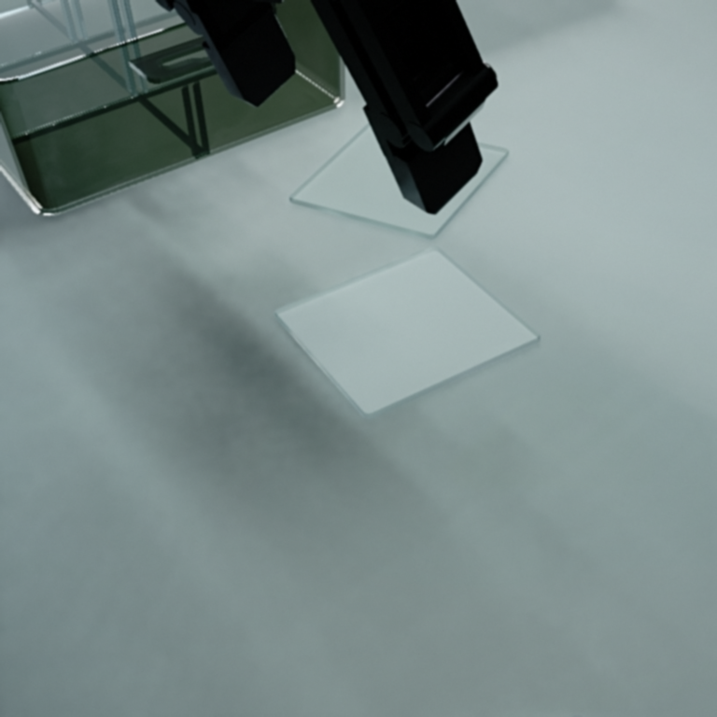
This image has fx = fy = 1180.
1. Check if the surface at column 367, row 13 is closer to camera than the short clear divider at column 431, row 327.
Yes.
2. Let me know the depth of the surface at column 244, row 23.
28.5 cm.
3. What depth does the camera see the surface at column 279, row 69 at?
29.8 cm.
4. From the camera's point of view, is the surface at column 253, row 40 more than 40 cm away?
No.
